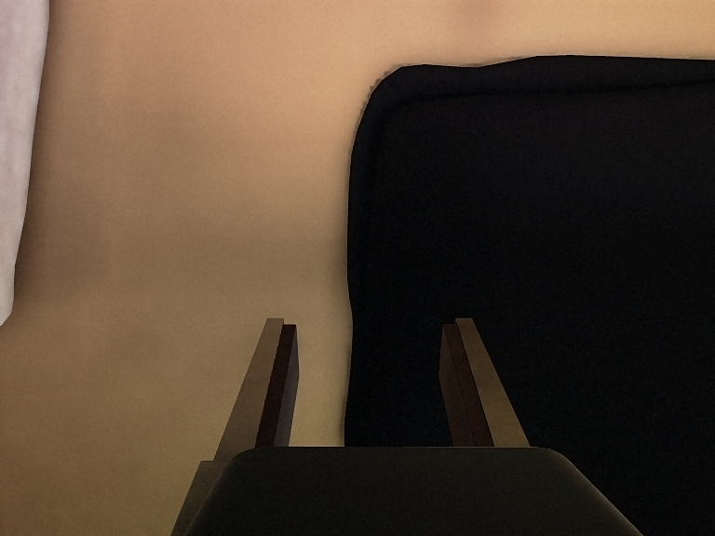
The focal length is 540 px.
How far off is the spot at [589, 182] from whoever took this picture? 15.5 centimeters
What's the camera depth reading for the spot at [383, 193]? 16.2 centimeters
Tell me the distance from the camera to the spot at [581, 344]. 17.2 centimeters
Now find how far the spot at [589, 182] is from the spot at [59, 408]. 20.0 centimeters
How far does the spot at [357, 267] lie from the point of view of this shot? 18.2 centimeters
